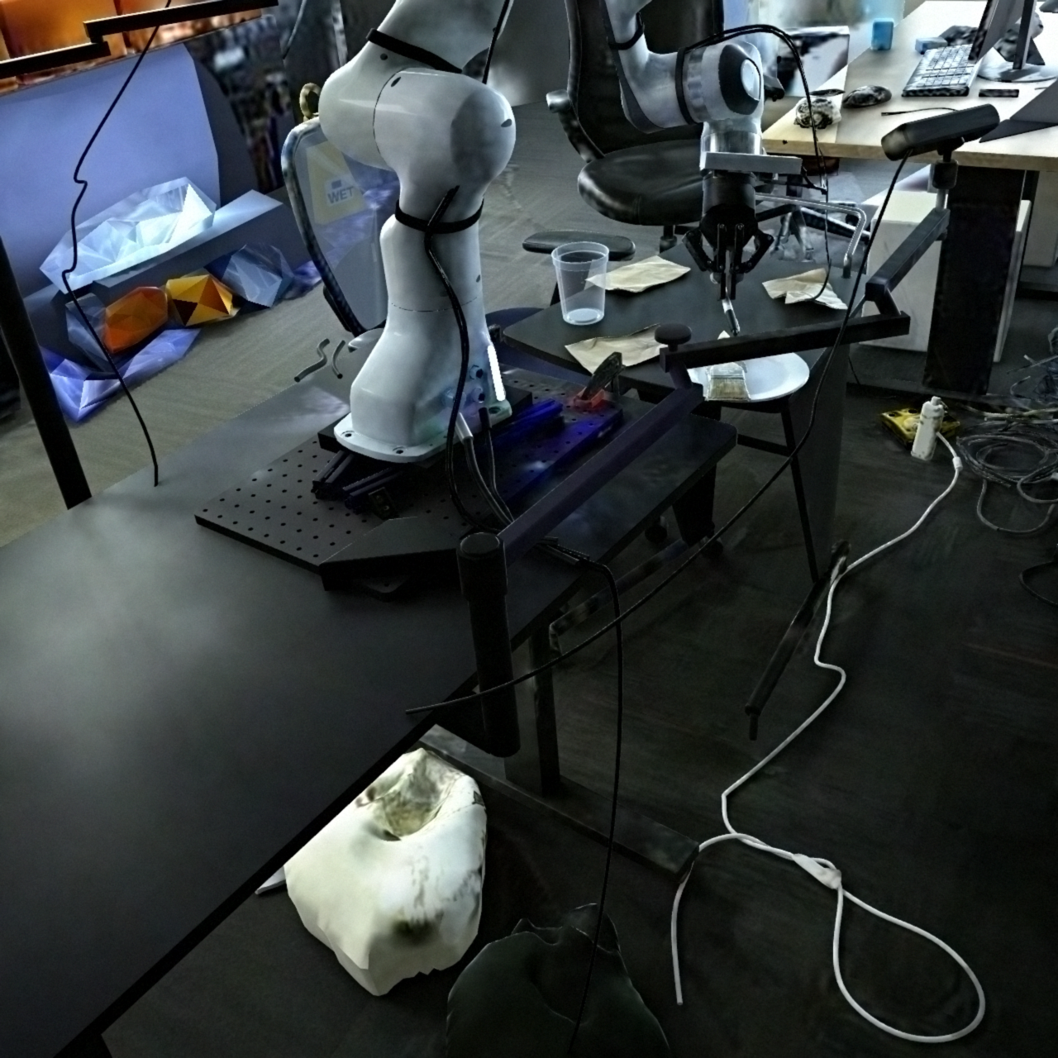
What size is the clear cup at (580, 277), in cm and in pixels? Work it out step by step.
Real size ~ 13.6 cm
Edges: (580, 242), (580, 324)
Size in pixels = 324 - 242 = 82 px
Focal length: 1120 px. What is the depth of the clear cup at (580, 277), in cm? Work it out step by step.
Distance from the camera = focal length * real size / size in pixels = 1120 * 13.6 / 82 = 185.8 cm
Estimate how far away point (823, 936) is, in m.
1.69
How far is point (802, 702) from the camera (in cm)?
209.7
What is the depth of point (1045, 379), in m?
2.98
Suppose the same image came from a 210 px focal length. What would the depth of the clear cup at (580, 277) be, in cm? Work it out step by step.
Distance from the camera = focal length * real size / size in pixels = 210 * 13.6 / 82 = 34.8 cm
